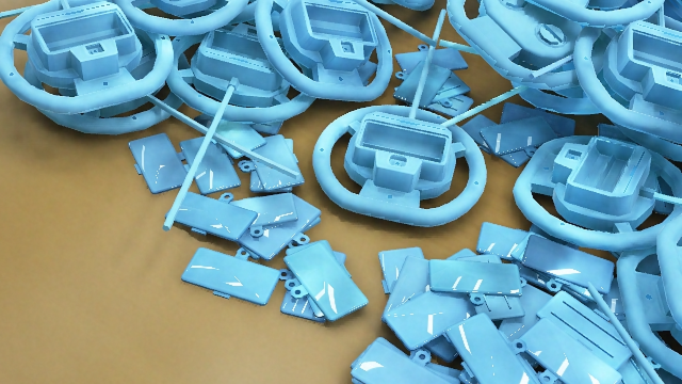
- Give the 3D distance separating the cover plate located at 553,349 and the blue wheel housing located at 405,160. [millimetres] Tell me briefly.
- Roughly 138 millimeters in a straight line.
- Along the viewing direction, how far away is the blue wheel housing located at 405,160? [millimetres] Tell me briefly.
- 490 millimeters or so.
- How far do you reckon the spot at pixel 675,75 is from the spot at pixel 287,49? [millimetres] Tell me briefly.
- ~237 millimeters
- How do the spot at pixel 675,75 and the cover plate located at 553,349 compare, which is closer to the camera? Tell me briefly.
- It looks like the cover plate located at 553,349 is nearer.
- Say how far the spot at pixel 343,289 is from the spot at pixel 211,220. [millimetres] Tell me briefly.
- About 87 millimeters, straight-line.
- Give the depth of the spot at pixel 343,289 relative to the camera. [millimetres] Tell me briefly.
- 444 millimeters, roughly.
